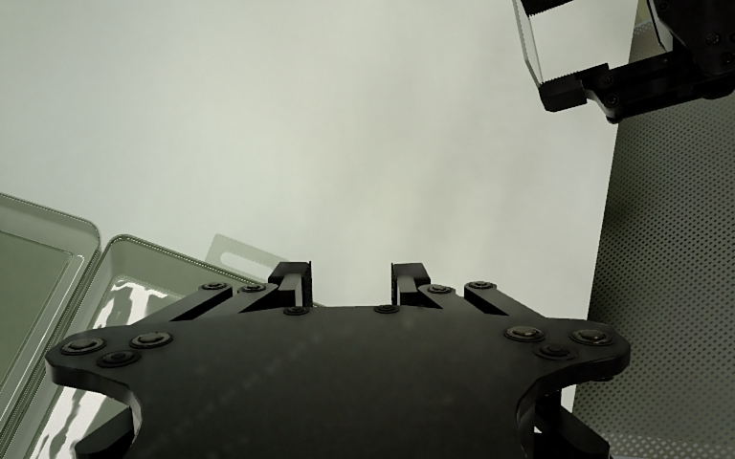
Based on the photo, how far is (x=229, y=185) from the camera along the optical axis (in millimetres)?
320

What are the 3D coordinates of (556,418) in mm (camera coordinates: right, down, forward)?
(34, 34, 104)

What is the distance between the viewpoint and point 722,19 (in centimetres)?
23.3

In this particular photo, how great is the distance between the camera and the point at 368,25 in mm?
412

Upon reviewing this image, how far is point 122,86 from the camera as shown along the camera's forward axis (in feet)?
1.047

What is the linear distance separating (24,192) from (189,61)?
12.0 cm

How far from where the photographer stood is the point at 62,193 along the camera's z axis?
28.3 cm

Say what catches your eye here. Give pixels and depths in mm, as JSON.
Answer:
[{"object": "short clear divider", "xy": [529, 55], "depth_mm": 261}]

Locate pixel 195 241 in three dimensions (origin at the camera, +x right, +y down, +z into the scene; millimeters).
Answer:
(-89, 6, 299)

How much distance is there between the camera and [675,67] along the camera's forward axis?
243 mm

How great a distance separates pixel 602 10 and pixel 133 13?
0.414 meters

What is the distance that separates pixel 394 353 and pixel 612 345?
0.033 meters

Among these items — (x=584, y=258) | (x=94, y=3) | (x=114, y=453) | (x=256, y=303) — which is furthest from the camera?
(x=584, y=258)

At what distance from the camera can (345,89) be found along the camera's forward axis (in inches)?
14.95

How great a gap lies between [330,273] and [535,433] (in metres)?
0.224

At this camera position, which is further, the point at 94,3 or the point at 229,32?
the point at 229,32

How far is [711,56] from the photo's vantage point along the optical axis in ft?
0.761

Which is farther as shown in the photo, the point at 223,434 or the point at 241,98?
the point at 241,98
